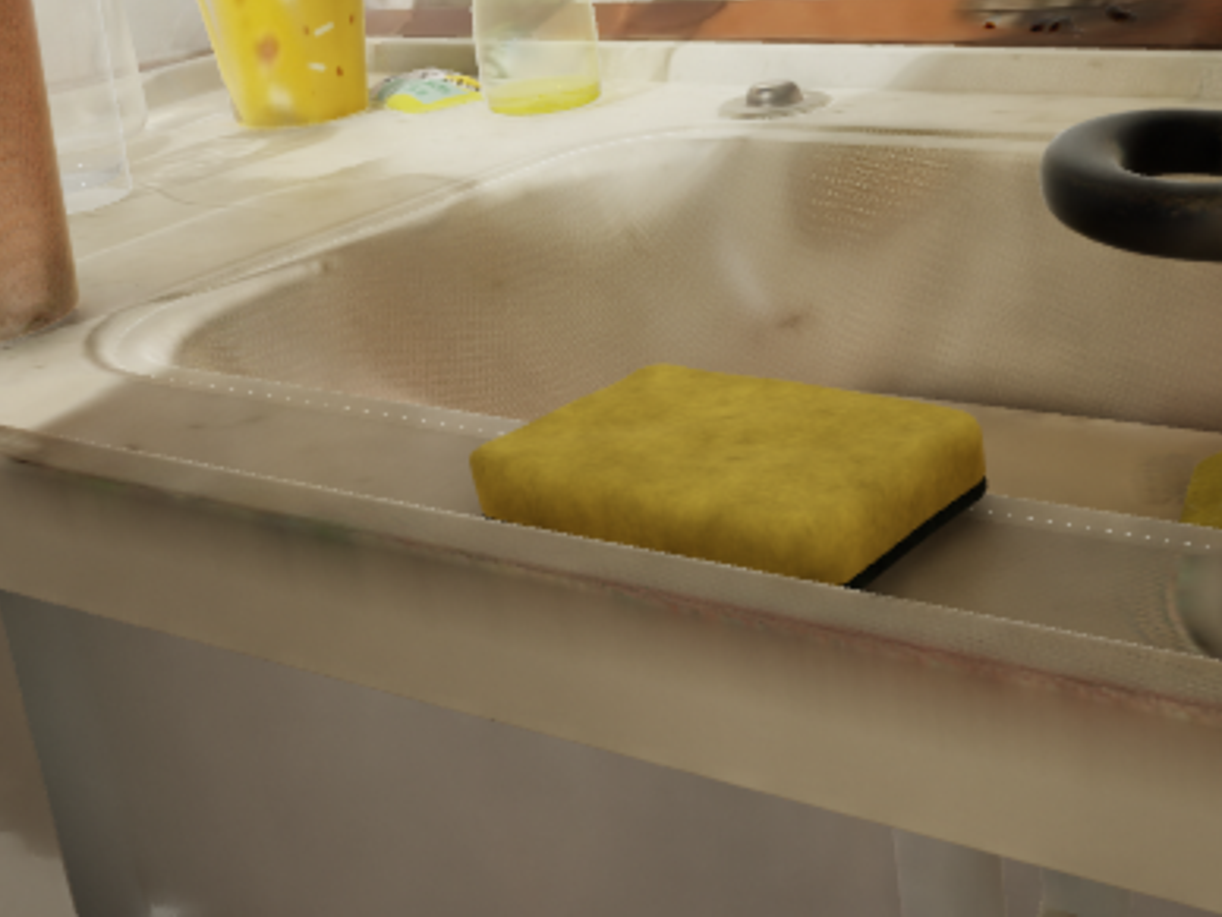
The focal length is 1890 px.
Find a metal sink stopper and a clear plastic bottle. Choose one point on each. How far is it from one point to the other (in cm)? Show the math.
Metal sink stopper: at (757, 96), depth ≈ 87.7 cm
Clear plastic bottle: at (559, 42), depth ≈ 90.5 cm
Difference in the image plane ≈ 10.1 cm
Depth difference = 90.5 - 87.7 = 2.8 cm
Total distance = sqrt(difference in the image plane^2 + depth difference^2) = sqrt(10.1^2 + 2.8^2) = 10.5 cm
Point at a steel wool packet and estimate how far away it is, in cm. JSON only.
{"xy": [414, 89], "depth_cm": 97.0}
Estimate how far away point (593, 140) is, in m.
0.856
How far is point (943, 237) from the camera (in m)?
0.790
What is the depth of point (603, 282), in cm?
82.5
